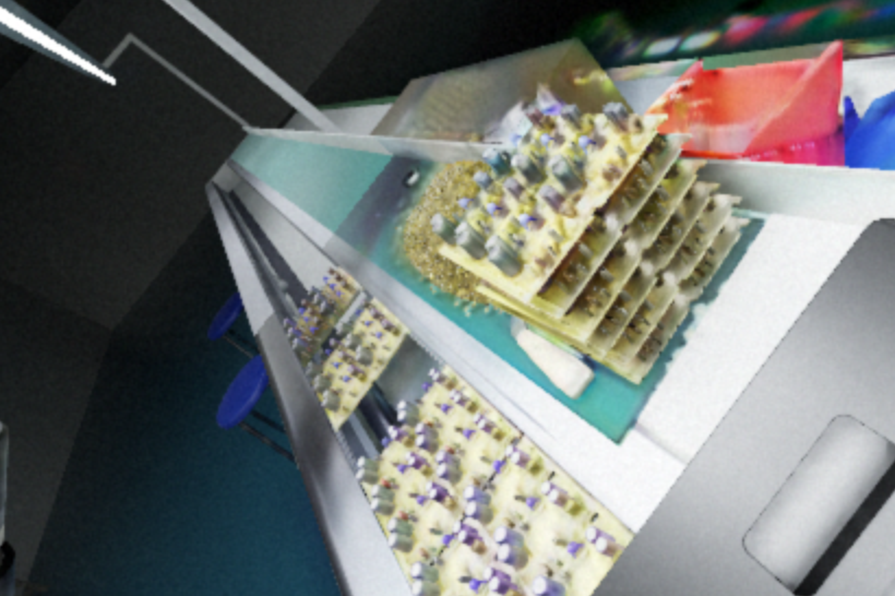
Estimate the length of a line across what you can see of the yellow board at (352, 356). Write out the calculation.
Actual size ≈ 14.1 cm
Edge pixels: (321, 399), (388, 310)
Size in pixels = √((388 - 321)² + (399 - 310)²) = 111 px
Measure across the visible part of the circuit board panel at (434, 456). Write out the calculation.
Actual size ≈ 14.4 cm
Edge pixels: (383, 528), (480, 394)
Size in pixels = √((480 - 383)² + (528 - 394)²) = 165 px
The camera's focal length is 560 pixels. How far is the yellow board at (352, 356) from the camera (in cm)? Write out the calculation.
Distance from the camera = focal length · actual size / size in pixels = 560 · 14.1 / 111 = 71.1 cm
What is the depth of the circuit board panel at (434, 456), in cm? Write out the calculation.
Distance from the camera = focal length · actual size / size in pixels = 560 · 14.4 / 165 = 48.9 cm
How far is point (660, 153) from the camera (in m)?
0.37
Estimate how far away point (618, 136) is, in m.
0.37
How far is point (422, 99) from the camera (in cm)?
114.1
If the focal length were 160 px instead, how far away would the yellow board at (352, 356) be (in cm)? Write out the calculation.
Distance from the camera = focal length · actual size / size in pixels = 160 · 14.1 / 111 = 20.3 cm
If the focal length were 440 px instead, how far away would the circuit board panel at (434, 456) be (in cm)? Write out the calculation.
Distance from the camera = focal length · actual size / size in pixels = 440 · 14.4 / 165 = 38.4 cm
